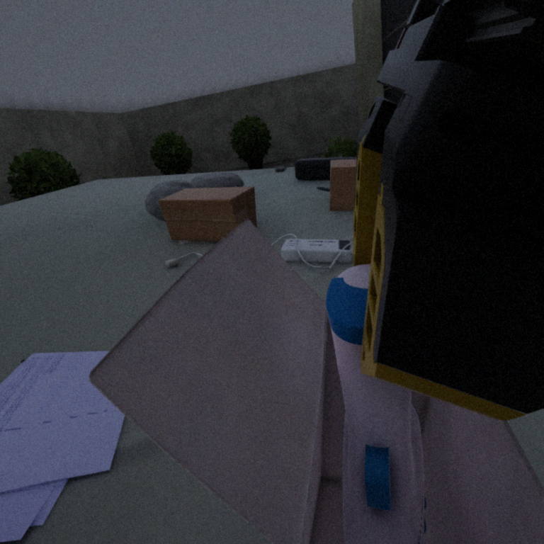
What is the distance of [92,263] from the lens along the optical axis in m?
0.77

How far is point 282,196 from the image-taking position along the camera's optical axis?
1.35m

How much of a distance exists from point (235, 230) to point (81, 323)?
46.3cm

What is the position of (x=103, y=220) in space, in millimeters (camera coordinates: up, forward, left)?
(183, 1176, 603)

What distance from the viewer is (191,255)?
77.6 cm

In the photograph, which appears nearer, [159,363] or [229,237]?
[159,363]

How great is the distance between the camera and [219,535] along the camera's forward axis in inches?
9.22

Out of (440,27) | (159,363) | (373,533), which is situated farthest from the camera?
(373,533)

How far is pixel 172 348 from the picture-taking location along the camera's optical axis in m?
0.09

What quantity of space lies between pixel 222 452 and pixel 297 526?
2.9 cm

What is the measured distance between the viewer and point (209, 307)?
11.3 cm

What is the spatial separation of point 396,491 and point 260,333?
8.8 centimetres

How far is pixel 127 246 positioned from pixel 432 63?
915 millimetres

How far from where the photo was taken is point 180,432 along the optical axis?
0.08m

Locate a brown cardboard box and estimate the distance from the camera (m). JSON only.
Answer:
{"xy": [207, 207], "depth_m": 0.806}

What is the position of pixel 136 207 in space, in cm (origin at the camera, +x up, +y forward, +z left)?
(26.2, 134.7, 55.5)

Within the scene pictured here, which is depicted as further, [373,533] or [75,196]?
[75,196]

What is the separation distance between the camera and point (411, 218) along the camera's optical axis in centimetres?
5.5
